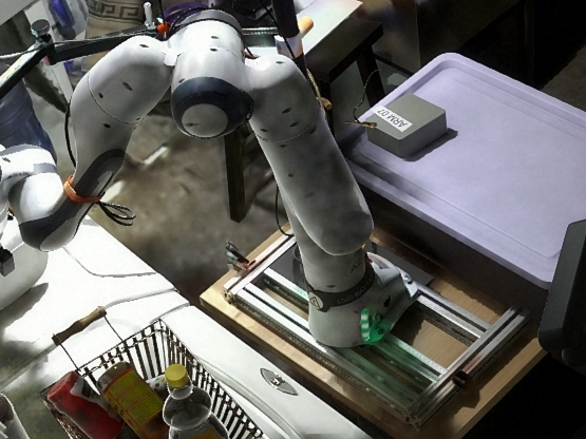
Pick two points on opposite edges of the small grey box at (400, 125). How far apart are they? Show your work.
True size ≈ 14.0 cm
Endpoints: (373, 143), (434, 105)
Size in pixels = √((434 - 373)² + (143 - 105)²) = 72 px
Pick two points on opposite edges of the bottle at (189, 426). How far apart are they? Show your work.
True size ≈ 8.0 cm
Endpoints: (169, 436), (214, 414)
Size in pixels = √((214 - 169)² + (436 - 414)²) = 50 px
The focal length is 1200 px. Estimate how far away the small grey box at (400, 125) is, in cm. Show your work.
Depth = focal length · true size / size in pixels = 1200 · 14.0 / 72 = 233.3 cm
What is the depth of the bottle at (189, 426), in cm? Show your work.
Depth = focal length · true size / size in pixels = 1200 · 8.0 / 50 = 192.0 cm
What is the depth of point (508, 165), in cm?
229.7
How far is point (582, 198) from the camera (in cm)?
220.2
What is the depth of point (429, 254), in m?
2.370
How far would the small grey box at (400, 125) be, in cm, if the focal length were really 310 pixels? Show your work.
Depth = focal length · true size / size in pixels = 310 · 14.0 / 72 = 60.3 cm
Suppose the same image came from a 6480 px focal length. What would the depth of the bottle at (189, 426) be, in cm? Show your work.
Depth = focal length · true size / size in pixels = 6480 · 8.0 / 50 = 1036.8 cm
